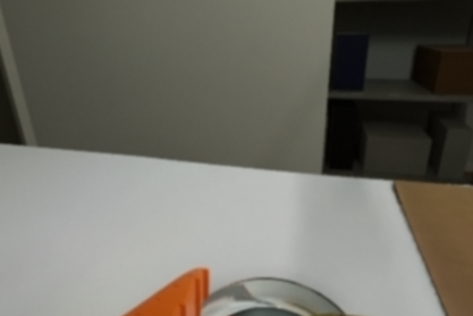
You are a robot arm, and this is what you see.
- Along the tool's pointing axis, how far past the tip is pixel (x=148, y=247)?
A. 5.6 inches B. 1.2 inches C. 0.6 inches D. 2.6 inches
- D.
- The gripper needs to line up with pixel (x=148, y=247); what side-to-side move does that take?
A. left: 2.3 inches B. right: 2.3 inches
- A.
